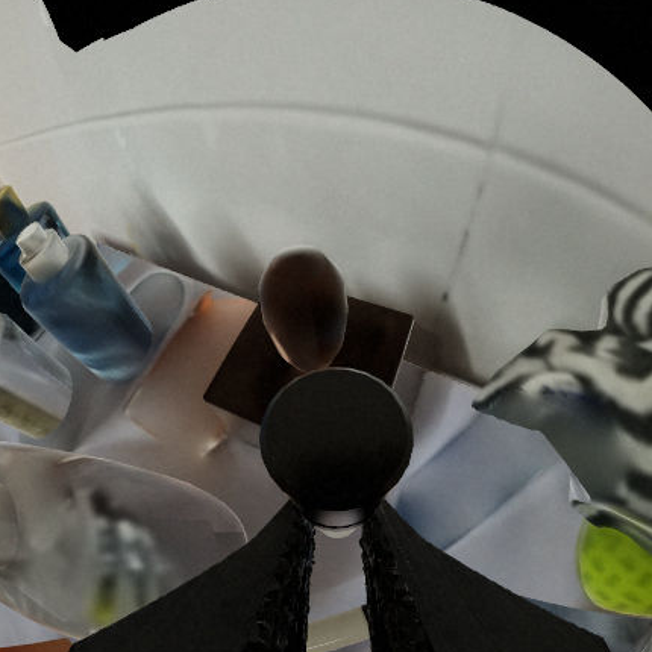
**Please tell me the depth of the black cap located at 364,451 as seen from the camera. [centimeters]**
3.5

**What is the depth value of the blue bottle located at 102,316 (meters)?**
0.153

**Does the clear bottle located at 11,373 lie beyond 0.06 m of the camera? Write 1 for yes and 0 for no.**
1

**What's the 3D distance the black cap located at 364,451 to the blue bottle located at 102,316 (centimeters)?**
17.1

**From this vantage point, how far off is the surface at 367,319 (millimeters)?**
138

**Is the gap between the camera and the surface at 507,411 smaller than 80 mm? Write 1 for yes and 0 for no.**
0

